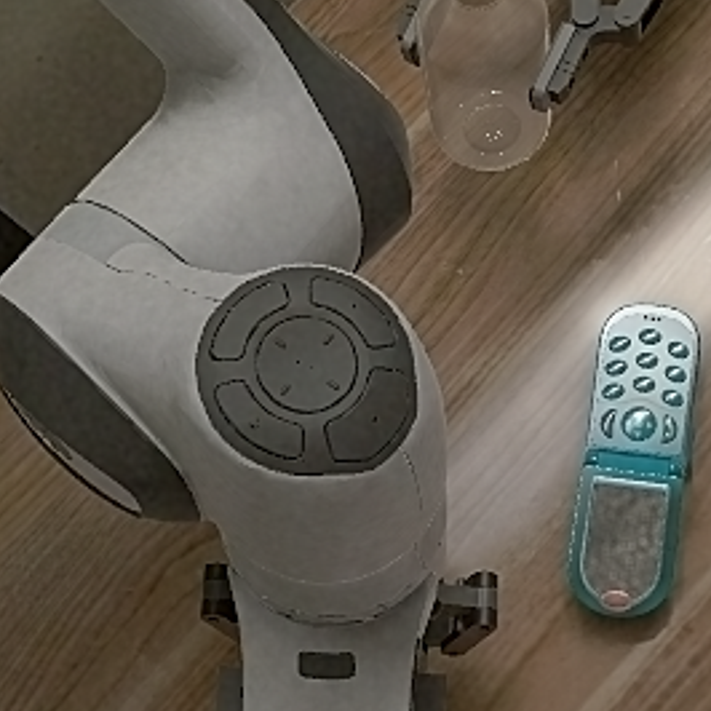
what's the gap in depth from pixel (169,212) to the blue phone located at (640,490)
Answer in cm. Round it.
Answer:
23 cm.
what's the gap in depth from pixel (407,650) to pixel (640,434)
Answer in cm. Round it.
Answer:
20 cm.
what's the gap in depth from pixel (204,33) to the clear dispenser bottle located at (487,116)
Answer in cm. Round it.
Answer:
18 cm.
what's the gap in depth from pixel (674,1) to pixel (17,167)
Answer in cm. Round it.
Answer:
106 cm.
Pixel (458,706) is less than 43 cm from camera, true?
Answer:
Nope.
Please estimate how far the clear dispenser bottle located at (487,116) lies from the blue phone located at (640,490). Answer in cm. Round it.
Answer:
20 cm.
